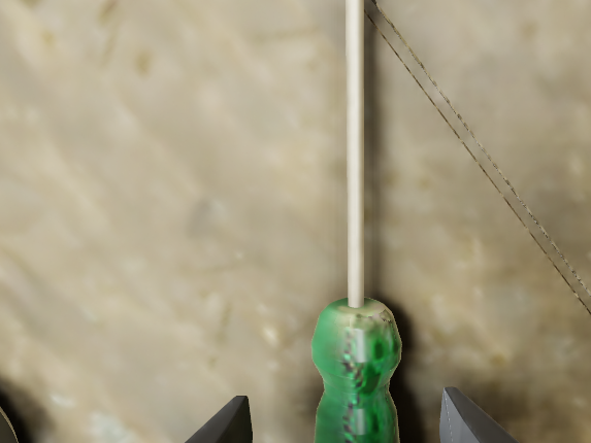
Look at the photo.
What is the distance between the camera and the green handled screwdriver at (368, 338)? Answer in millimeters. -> About 98 mm
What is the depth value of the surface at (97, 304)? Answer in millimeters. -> About 124 mm
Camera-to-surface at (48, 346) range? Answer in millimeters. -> About 129 mm
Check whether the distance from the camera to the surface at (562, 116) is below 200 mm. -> Yep
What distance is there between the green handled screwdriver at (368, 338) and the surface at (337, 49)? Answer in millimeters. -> About 63 mm
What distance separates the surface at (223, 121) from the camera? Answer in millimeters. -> About 110 mm
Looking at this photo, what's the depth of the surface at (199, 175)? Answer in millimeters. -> About 113 mm
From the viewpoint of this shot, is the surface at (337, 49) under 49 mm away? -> Nope
